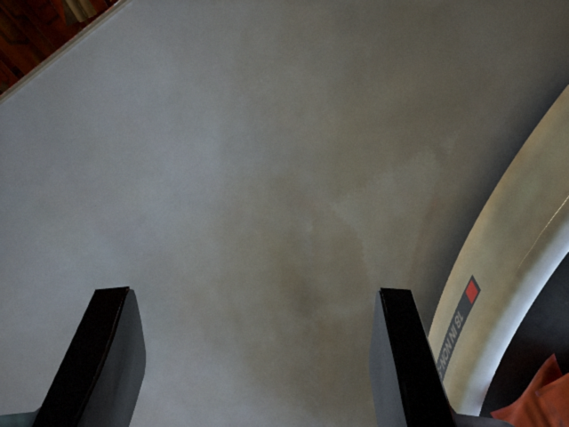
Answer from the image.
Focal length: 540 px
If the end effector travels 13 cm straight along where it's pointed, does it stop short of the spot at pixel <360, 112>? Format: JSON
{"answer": false}

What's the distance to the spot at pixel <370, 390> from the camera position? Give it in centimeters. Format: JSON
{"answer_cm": 21.6}

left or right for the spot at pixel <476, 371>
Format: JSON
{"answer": "right"}

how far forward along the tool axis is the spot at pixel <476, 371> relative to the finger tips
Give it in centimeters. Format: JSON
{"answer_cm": 2.8}

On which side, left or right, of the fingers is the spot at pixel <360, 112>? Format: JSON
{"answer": "right"}

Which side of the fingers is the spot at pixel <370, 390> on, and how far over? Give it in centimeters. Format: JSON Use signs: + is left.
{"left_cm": -4.0}

